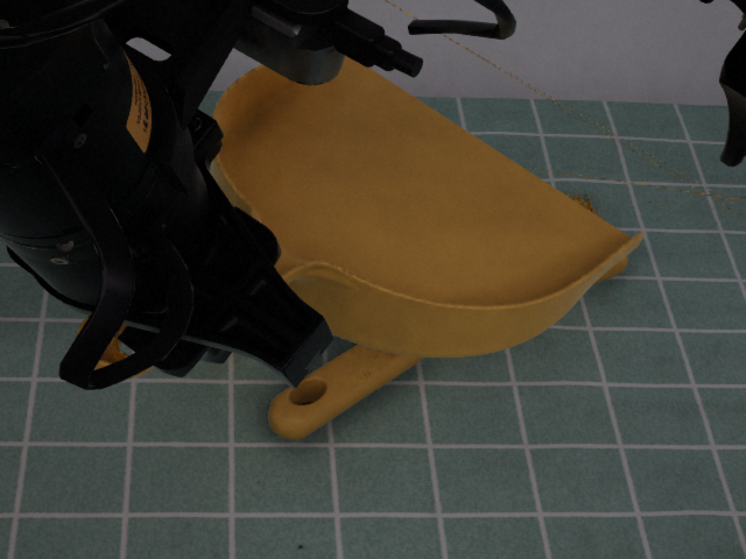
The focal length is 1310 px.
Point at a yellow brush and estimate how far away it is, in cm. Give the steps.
Pixel: (338, 390)
Edge pixels: (328, 362), (355, 403)
Size in pixels = sqrt((355 - 328)**2 + (403 - 362)**2) = 49 px
Real size ~ 2.4 cm
Distance = focal length * real size / size in pixels = 1310 * 2.4 / 49 = 64.2 cm
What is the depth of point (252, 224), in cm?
41.5
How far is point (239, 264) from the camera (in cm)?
39.0
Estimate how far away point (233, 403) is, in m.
0.64
